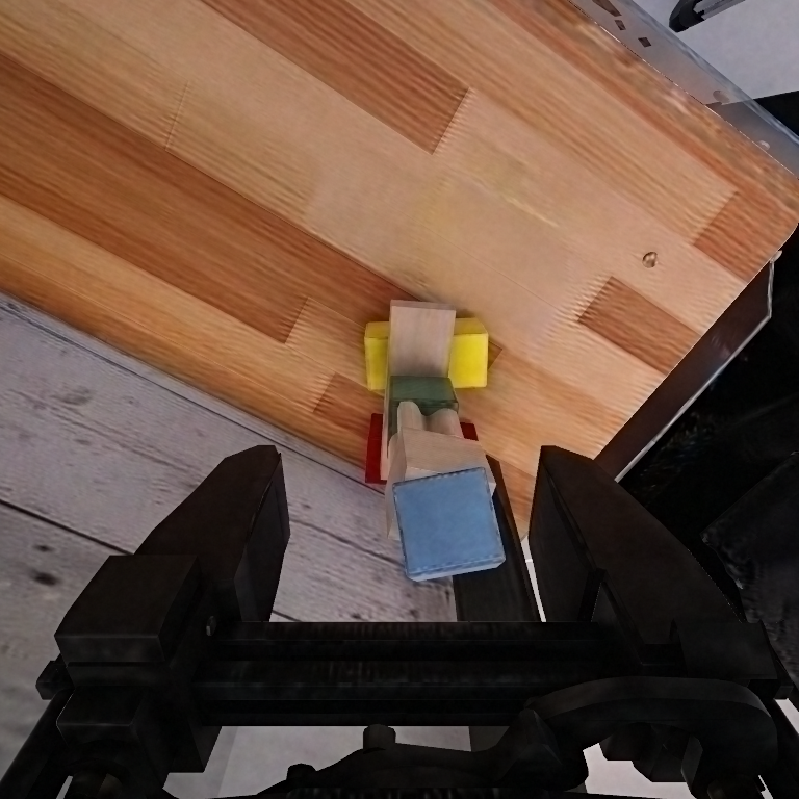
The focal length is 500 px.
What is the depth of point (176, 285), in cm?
25.6
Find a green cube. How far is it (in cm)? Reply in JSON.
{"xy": [423, 395], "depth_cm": 20.7}
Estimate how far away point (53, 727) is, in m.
0.061
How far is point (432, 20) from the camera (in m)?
0.208
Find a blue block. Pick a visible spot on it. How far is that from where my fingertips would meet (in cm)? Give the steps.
Where the fingertips would meet: pixel (408, 485), depth: about 10.9 cm
Blue block: pixel (458, 526), depth: about 14.7 cm
Forward = object depth - fingertip depth = 14.7 - 10.9 = 3.8 cm
Right of the fingertips: about 1.5 cm
Down from the fingertips: about 1.9 cm
Straight-line distance = sqrt(forward^2 + right^2 + down^2) = sqrt(3.8^2 + 1.5^2 + 1.9^2) = 4.5 cm
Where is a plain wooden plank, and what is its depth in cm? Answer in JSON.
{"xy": [409, 329], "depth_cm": 22.0}
